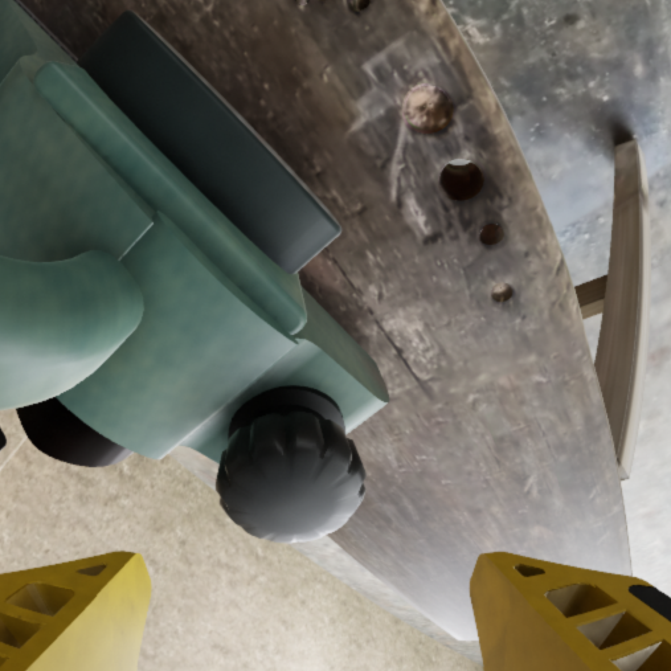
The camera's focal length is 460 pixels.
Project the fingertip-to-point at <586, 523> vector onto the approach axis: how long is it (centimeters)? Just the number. 16.6
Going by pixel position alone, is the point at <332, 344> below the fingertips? no
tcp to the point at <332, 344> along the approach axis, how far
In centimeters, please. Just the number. 11.6
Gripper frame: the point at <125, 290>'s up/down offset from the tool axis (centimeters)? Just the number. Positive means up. +5.1
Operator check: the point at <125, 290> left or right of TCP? left
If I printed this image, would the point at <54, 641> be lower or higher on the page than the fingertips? lower
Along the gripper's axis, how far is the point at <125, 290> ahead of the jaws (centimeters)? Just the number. 5.3
